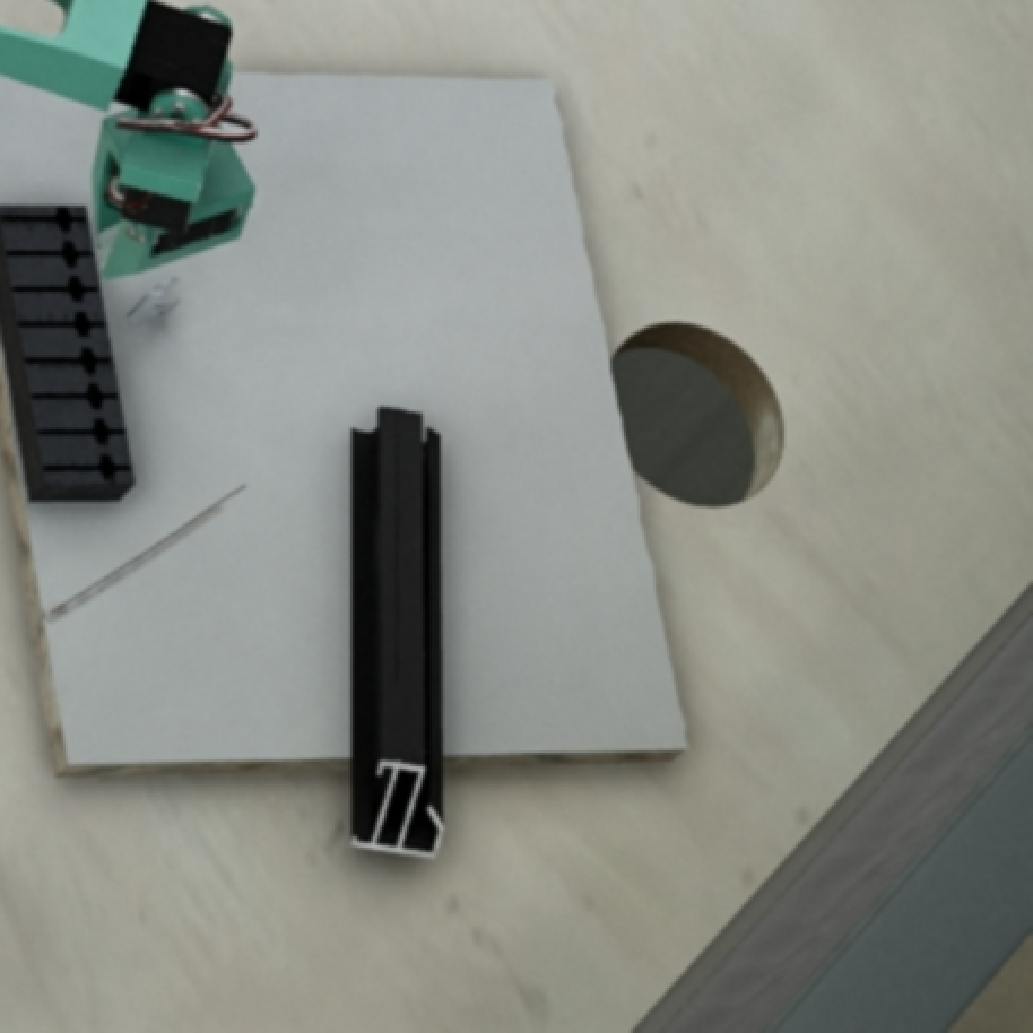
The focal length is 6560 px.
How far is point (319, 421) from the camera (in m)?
2.549
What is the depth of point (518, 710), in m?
2.531
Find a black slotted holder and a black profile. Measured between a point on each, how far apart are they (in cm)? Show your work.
Black slotted holder: at (48, 308), depth ≈ 250.1 cm
Black profile: at (405, 751), depth ≈ 247.3 cm
Difference in the image plane ≈ 21.5 cm
Depth difference = 250.1 − 247.3 = 2.8 cm
Total distance = √(difference in the image plane² + depth difference²) = √(21.5² + 2.8²) = 21.7 cm
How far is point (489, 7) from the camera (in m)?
2.681
